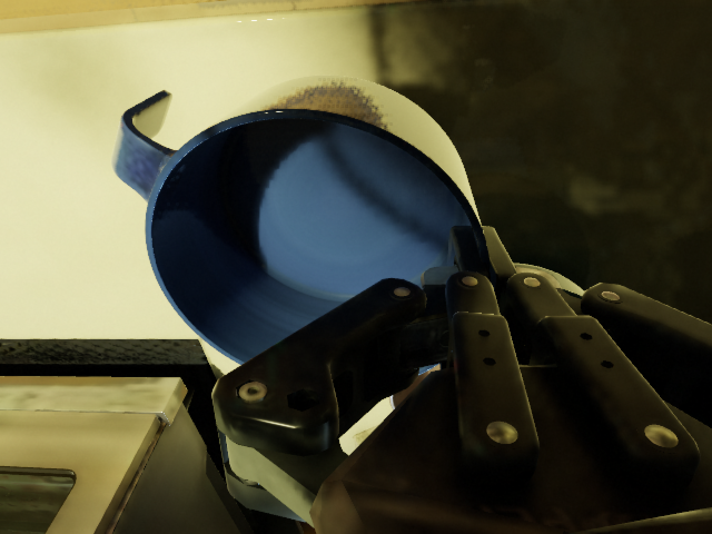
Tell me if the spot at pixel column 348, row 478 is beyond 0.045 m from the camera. Yes
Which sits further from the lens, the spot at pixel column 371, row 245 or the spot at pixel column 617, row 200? spot at pixel column 617, row 200
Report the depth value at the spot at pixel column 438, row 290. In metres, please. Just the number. 0.138
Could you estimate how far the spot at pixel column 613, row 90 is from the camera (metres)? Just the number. 0.206
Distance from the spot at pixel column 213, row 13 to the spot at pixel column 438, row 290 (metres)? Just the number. 0.160
